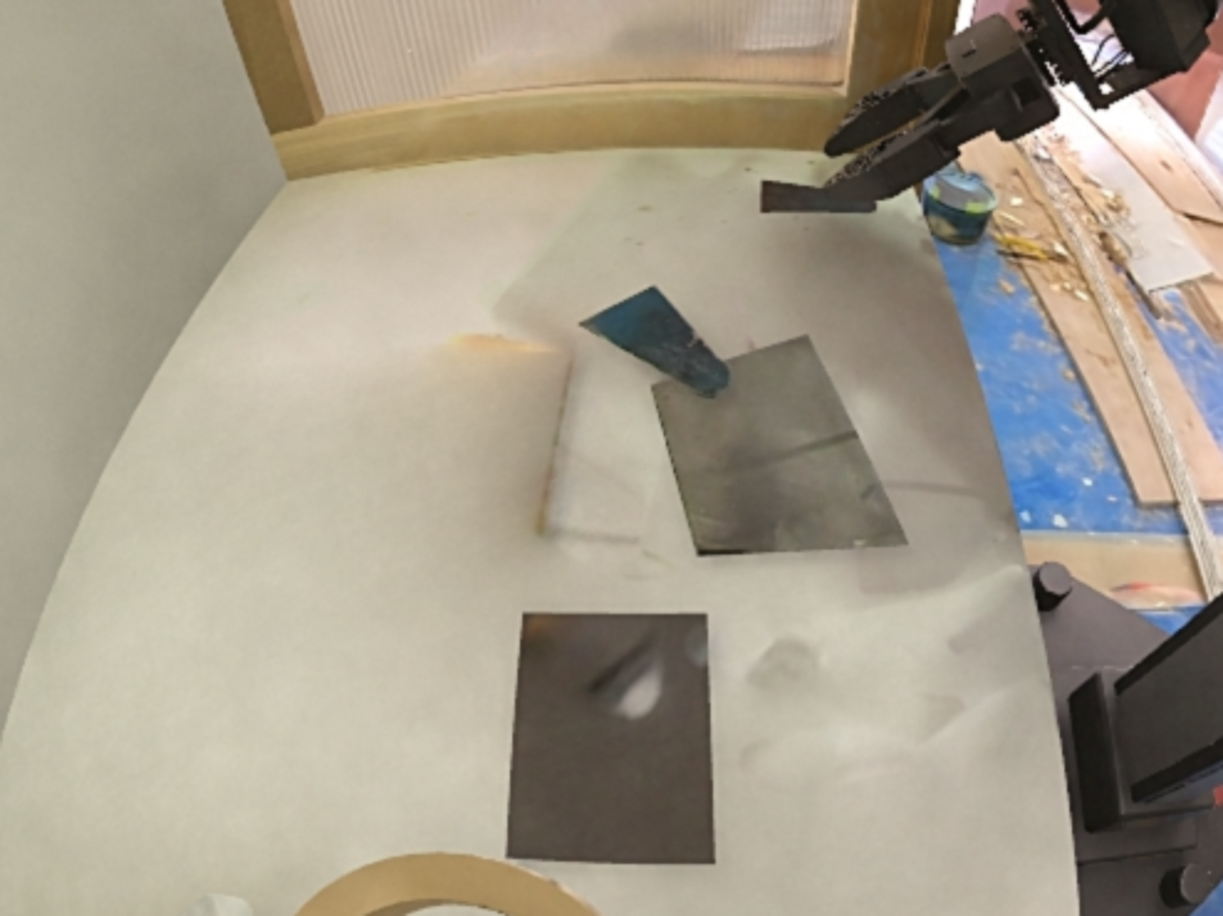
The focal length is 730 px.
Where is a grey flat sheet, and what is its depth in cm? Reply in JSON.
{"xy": [776, 464], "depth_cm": 35.9}
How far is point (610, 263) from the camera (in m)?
0.448
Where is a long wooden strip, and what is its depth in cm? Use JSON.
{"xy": [1112, 372], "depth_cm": 149.5}
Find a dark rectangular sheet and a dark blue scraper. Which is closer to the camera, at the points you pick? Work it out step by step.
Dark rectangular sheet: at (617, 719), depth: about 29.3 cm
Dark blue scraper: at (637, 320), depth: about 41.5 cm
Compare the depths: 29.3 < 41.5
Closer to the camera: dark rectangular sheet
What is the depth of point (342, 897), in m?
0.135
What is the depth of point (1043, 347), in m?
1.555
